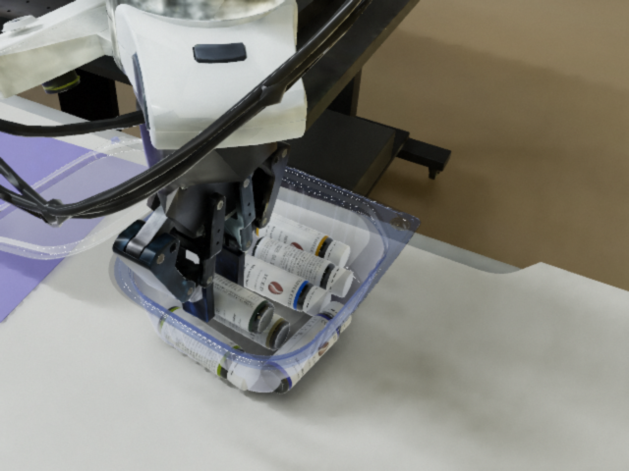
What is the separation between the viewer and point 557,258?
1.66m

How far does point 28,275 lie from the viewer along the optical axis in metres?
0.51

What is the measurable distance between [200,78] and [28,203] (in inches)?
3.22

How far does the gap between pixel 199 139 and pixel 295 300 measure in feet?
0.89

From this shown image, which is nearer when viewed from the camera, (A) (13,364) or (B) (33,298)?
(A) (13,364)

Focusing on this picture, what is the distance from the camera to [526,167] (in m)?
1.94

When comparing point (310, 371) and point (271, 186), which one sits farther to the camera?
point (310, 371)

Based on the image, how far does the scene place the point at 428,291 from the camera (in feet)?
1.75

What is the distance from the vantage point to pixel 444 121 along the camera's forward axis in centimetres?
209.4

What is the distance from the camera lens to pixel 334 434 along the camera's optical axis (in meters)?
0.43

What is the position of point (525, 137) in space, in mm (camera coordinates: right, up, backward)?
(638, 296, -2054)

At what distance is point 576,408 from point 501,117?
1.79m

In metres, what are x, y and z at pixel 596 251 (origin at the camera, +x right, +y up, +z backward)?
(0.698, -0.040, -1.683)

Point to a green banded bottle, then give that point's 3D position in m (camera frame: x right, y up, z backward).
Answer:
(221, 373), at (-0.060, -0.090, -0.441)

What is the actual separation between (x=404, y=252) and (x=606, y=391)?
18.4 centimetres

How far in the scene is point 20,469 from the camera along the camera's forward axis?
1.312 ft

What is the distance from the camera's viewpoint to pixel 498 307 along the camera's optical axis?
524mm

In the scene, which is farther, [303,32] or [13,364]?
[303,32]
